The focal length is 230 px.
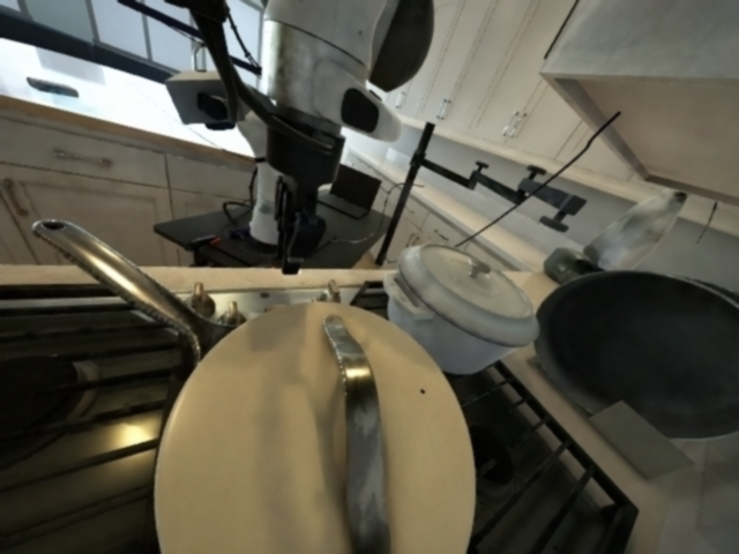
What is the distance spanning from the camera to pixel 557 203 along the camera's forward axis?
14.30 inches

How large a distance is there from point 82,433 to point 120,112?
1444 mm

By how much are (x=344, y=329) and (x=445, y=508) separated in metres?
0.133

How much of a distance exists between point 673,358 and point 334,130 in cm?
71.4

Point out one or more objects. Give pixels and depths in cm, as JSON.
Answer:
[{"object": "hob grate", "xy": [149, 547], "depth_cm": 15.7}, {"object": "grey rectangular slab", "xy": [622, 434], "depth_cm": 41.5}, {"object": "white lidded pot", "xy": [418, 323], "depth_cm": 34.0}]

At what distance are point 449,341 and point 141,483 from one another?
1.152 ft

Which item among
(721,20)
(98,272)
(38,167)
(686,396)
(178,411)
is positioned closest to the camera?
(178,411)

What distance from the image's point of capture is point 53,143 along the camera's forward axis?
0.890 meters

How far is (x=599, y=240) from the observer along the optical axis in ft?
3.415

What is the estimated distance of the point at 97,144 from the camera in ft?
3.082

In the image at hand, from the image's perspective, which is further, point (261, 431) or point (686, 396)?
point (686, 396)

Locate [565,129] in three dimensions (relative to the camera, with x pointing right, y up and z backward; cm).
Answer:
(117.5, 88.4, -136.8)

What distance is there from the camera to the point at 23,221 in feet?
3.232

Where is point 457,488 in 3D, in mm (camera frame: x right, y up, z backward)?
(56, -134, -144)

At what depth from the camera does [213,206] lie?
125.3cm

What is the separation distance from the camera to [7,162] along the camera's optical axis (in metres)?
0.871

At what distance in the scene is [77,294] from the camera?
0.936ft

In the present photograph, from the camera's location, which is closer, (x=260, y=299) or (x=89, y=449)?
(x=89, y=449)
